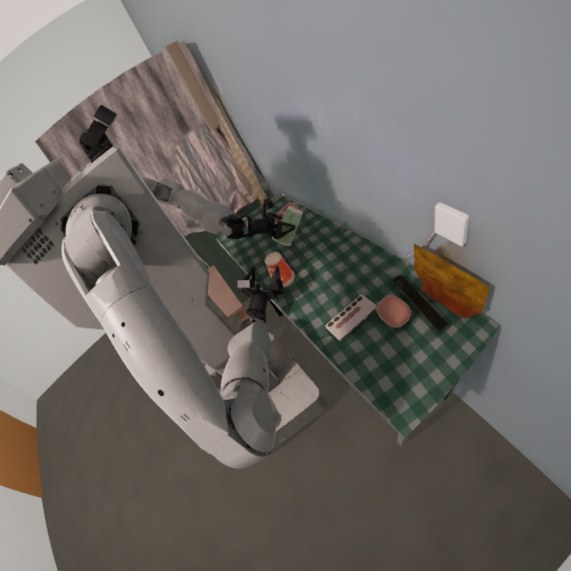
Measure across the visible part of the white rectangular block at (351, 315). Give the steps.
True size ~ 15.7 cm
Edge pixels: (331, 334), (369, 300)
Size in pixels = sqrt((369 - 331)**2 + (334 - 300)**2) = 51 px
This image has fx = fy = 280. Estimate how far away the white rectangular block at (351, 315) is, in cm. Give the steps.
Distance = focal length * true size / size in pixels = 280 * 15.7 / 51 = 86.2 cm
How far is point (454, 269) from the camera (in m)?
0.642
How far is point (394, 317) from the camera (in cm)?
73.4
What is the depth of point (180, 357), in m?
0.384
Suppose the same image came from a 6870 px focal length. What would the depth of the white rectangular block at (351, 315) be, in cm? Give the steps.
Distance = focal length * true size / size in pixels = 6870 * 15.7 / 51 = 2114.9 cm
